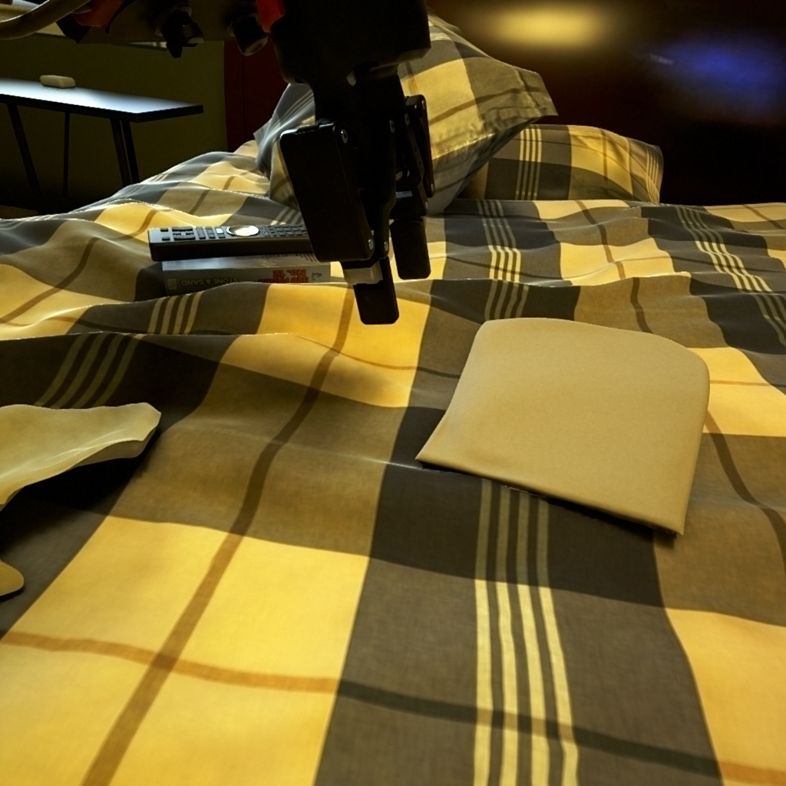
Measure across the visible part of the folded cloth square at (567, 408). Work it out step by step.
Actual size: about 17.0 cm
Endpoints: (459, 379), (699, 444)
Size in the image = sqrt((699 - 459)^2 + (444 - 379)^2) = 249 px
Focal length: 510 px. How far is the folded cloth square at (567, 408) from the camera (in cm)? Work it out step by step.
Distance from the camera = focal length * actual size / size in the image = 510 * 17.0 / 249 = 34.8 cm
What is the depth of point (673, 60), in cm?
124.1
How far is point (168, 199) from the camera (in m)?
0.81
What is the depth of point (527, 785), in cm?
20.0
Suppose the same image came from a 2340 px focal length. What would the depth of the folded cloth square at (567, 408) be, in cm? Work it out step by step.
Distance from the camera = focal length * actual size / size in the image = 2340 * 17.0 / 249 = 159.8 cm
